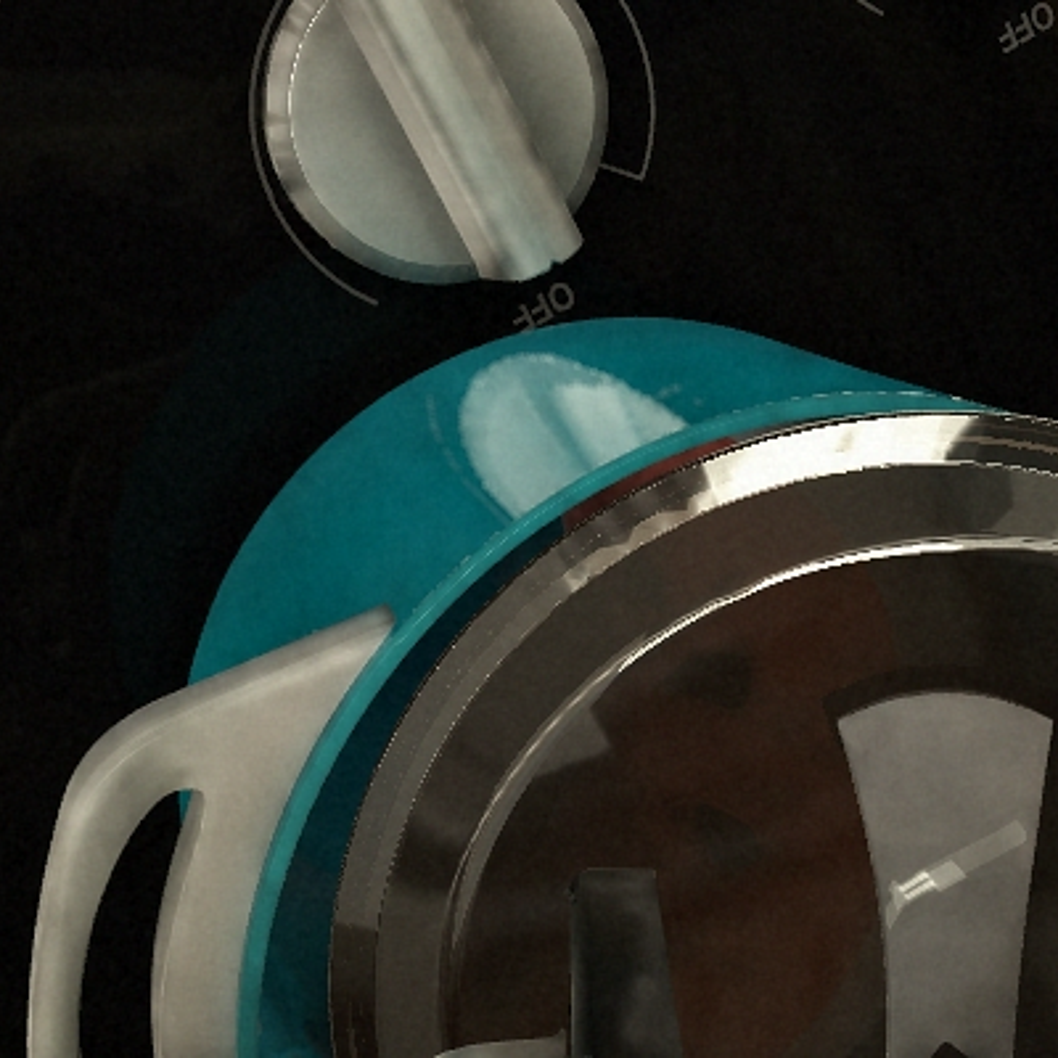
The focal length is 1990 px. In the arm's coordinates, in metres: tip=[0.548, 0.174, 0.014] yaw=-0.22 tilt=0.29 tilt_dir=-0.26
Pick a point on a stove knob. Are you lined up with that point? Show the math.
Stove knob: at (374, 160)
Spot straight below the gripper: (835, 908)
Gap right in the image ≈ -0.025 m
Gap up in the image ≈ 0.062 m
Image right, in the arm's axes = (cos(yaw), sin(yaw)) = (cos(-0.22), sin(-0.22)) = (0.976, -0.218)
Image up, in the arm's axes = (-sin(yaw), cos(yaw)) = (0.218, 0.976)
Move = gap right × image right + gap up × image up = -0.025 × (0.976, -0.218) + 0.062 × (0.218, 0.976) = (-0.011, 0.066) m
Target = tip + move = (0.548, 0.174) + (-0.011, 0.066) = (0.537, 0.240) m
Length of the move = √((-0.011)² + 0.066²) = 0.067 m
Lined up (within 0.02 m)? 0.067 ≥ 0.02, so no
